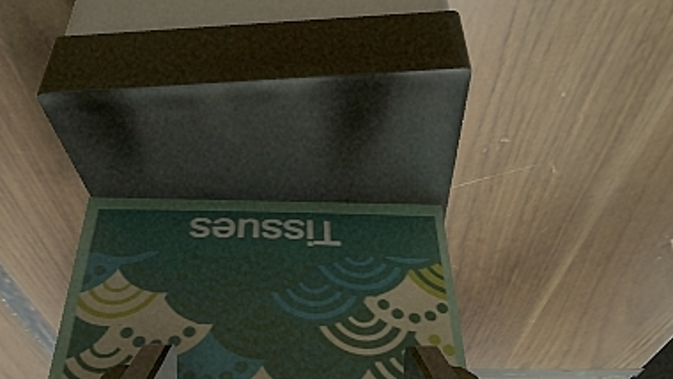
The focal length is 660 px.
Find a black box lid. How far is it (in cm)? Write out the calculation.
Position in the image: (374, 126)
Endpoints: (39, 89), (463, 115)
Apparent size = √((463 − 39)² + (115 − 89)²) = 425 px
Physical size ≈ 11.2 cm
Depth = focal length × physical size ÷ apparent size = 660 × 11.2 ÷ 425 = 17.4 cm
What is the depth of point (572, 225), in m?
0.368
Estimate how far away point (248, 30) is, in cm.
17.9
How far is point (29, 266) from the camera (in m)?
0.406
